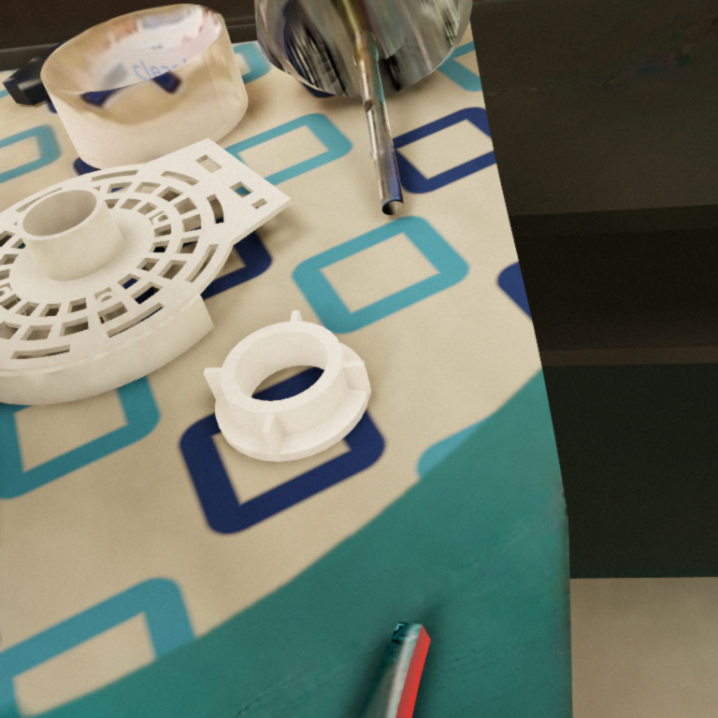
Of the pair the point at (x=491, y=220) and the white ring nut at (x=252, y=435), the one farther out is the point at (x=491, y=220).
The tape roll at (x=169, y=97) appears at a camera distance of 317 mm.
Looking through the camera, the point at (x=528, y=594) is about 174 mm away.
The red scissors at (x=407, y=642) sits 162 mm from the camera.
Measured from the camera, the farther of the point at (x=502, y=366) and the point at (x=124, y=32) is the point at (x=124, y=32).
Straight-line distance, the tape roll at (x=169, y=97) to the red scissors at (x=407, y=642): 239 mm.
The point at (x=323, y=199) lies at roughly 295 mm from the camera.
